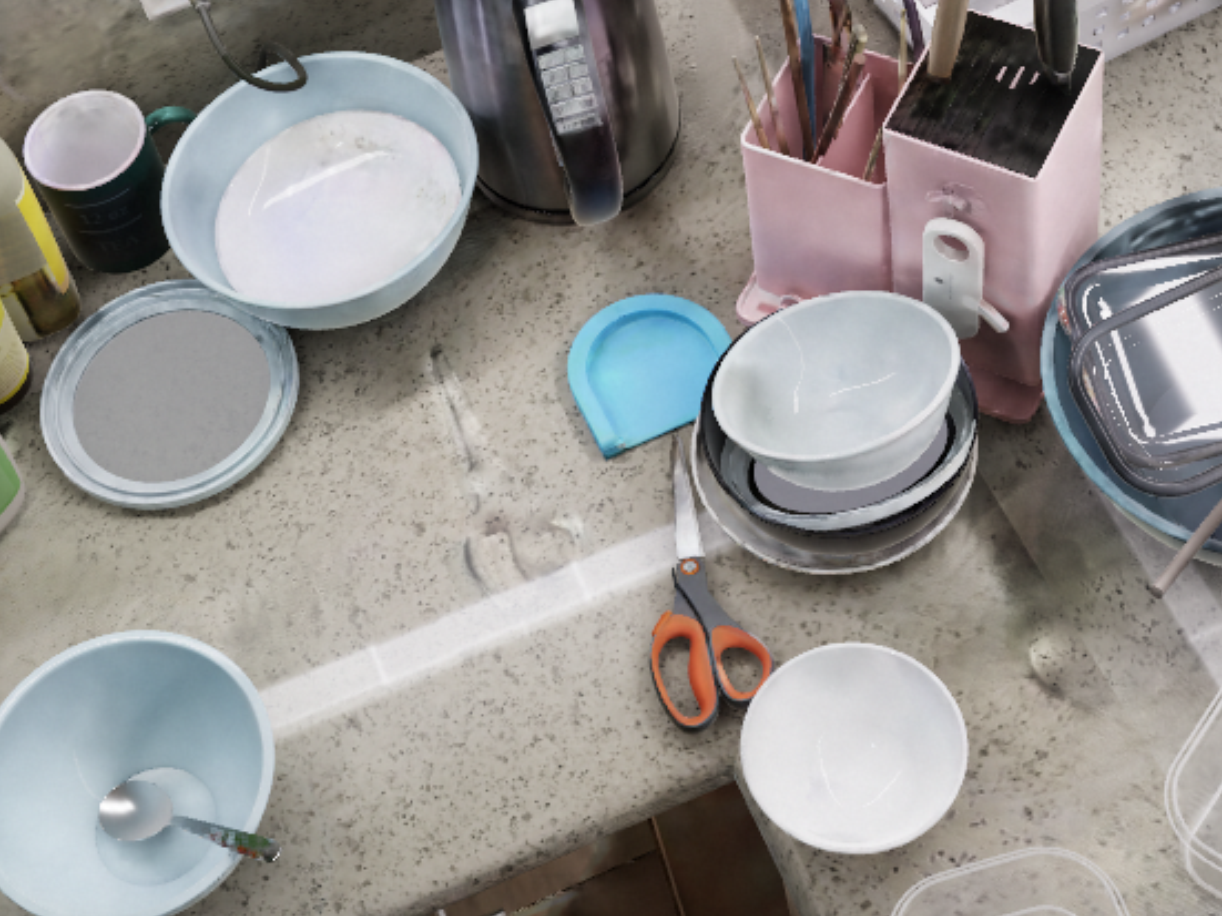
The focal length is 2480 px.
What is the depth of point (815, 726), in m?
1.46
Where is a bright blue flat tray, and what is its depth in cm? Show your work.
Pixel: (664, 351)
Edge pixels: (574, 401), (722, 327)
Apparent size = √((722 - 574)² + (401 - 327)²) = 165 px
True size ≈ 11.1 cm
Depth = focal length × true size / apparent size = 2480 × 11.1 / 165 = 166.8 cm
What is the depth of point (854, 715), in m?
1.46
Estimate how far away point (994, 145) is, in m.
1.42
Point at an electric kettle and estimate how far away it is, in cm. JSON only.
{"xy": [591, 69], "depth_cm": 153.5}
